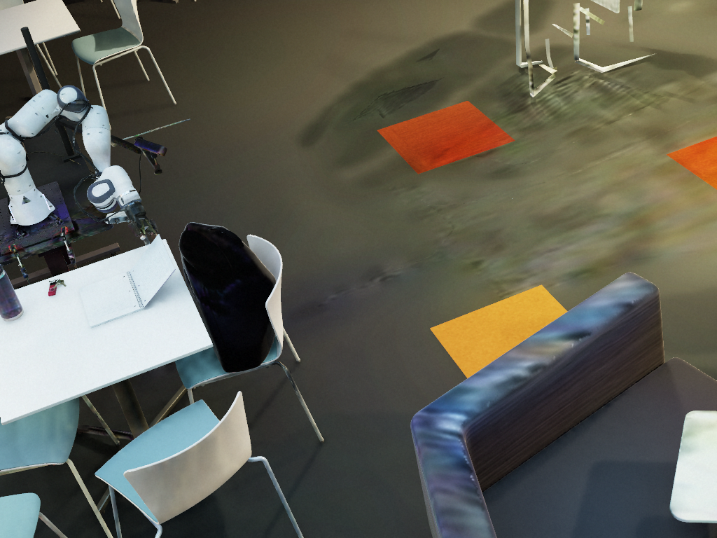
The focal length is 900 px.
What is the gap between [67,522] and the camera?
360.7cm

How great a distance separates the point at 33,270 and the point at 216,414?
5.567 ft

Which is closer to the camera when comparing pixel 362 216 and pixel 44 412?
pixel 44 412

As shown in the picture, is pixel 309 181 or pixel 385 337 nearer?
pixel 385 337

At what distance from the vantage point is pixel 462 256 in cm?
461.7

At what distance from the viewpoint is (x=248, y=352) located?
11.137 feet

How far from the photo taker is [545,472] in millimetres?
2949

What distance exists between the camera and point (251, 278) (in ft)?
10.960

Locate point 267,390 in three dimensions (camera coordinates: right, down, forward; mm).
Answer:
(-411, 547, 4041)

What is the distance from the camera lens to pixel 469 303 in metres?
4.324

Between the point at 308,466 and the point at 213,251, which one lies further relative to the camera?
the point at 308,466

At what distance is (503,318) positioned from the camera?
13.817ft

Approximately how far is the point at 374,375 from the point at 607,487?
1.377 m

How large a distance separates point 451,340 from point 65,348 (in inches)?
67.97

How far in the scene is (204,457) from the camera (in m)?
2.863

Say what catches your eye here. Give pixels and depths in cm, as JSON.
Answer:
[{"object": "spiral notebook", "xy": [110, 303], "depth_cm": 346.9}, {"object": "chair", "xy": [185, 466], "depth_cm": 282.0}]

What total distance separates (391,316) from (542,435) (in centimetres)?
141.4

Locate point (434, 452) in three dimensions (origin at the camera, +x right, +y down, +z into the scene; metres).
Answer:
(0.225, 0.542, 2.655)
